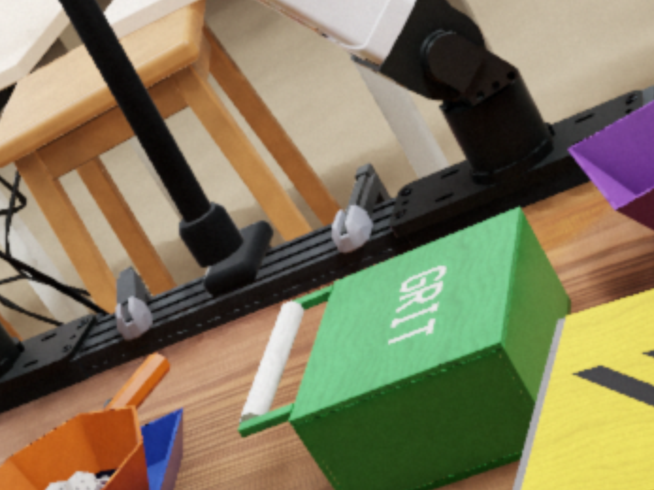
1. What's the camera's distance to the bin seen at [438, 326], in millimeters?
849
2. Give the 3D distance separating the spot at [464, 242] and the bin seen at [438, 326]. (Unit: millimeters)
91
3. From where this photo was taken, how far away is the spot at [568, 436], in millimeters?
603
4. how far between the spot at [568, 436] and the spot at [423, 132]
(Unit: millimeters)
1754
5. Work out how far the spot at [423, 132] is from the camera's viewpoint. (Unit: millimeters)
2339
